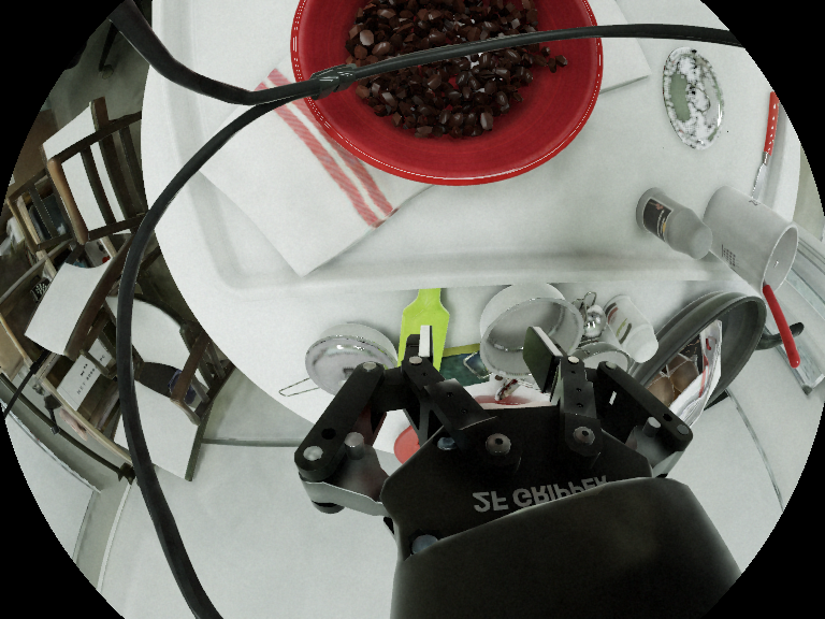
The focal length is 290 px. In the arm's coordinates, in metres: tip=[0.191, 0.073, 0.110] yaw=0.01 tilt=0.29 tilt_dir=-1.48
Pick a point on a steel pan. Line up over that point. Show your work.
Steel pan: at (385, 346)
Going straight down, the gripper lands at: (465, 281)
Offset right in the picture ≈ -0.067 m
Offset up in the picture ≈ -0.081 m
Picture right, in the arm's axes = (cos(yaw), sin(yaw)) = (cos(0.01), sin(0.01)) = (1.000, 0.010)
Picture up, in the arm's axes = (-sin(yaw), cos(yaw)) = (-0.010, 1.000)
Move = offset right × picture right + offset up × picture up = -0.067 × (1.000, 0.010) + (-0.081) × (-0.010, 1.000) = (-0.066, -0.082) m
New position = tip + move = (0.191, 0.073) + (-0.066, -0.082) = (0.125, -0.009) m
Length of the move = √((-0.066)² + (-0.082)²) = 0.105 m
Lined up before moving (within 0.02 m)? 0.105 ≥ 0.02, so no
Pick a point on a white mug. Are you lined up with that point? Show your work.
White mug: at (731, 239)
Going straight down, the gripper lands at: (465, 281)
Offset right in the picture ≈ 0.267 m
Offset up in the picture ≈ 0.076 m
Picture right, in the arm's axes = (cos(yaw), sin(yaw)) = (cos(0.01), sin(0.01)) = (1.000, 0.010)
Picture up, in the arm's axes = (-sin(yaw), cos(yaw)) = (-0.010, 1.000)
Move = offset right × picture right + offset up × picture up = 0.267 × (1.000, 0.010) + 0.076 × (-0.010, 1.000) = (0.266, 0.079) m
New position = tip + move = (0.191, 0.073) + (0.266, 0.079) = (0.457, 0.152) m
Length of the move = √(0.266² + 0.079²) = 0.277 m
Lined up (within 0.02 m)? 0.277 ≥ 0.02, so no
